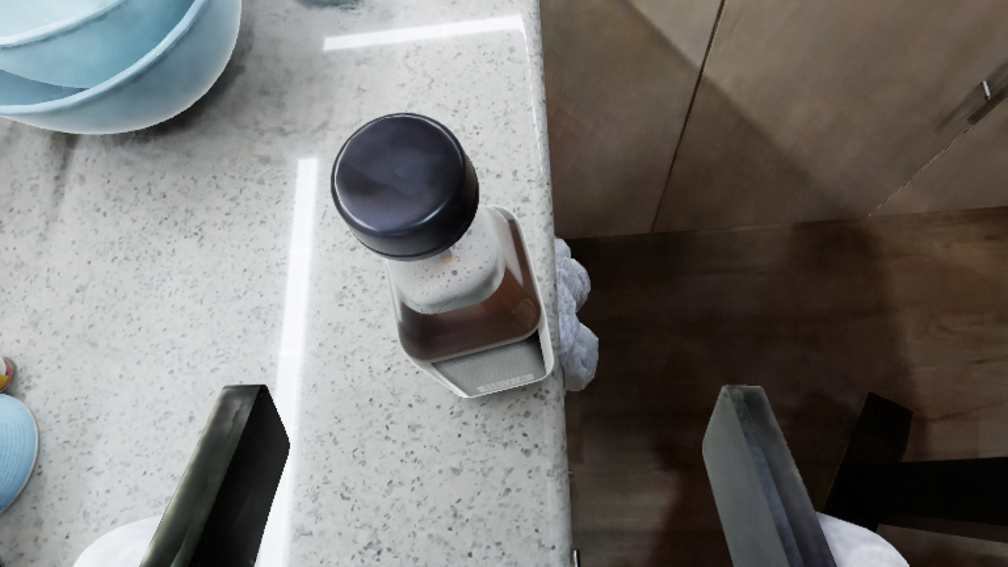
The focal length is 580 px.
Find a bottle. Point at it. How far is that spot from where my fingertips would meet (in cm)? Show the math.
Where the fingertips would meet: pixel (493, 367), depth ≈ 12.6 cm
Bottle: pixel (456, 336), depth ≈ 23.2 cm
Ahead = object depth - fingertip depth = 23.2 - 12.6 = 10.6 cm
Right of the fingertips ≈ -1.7 cm
Down from the fingertips ≈ 0.3 cm
Total distance = √(ahead² + right² + down²) = √(10.6² + (-1.7)² + 0.3²) = 10.7 cm
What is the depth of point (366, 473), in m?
0.348
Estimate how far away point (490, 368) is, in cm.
27.6
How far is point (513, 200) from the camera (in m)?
0.394
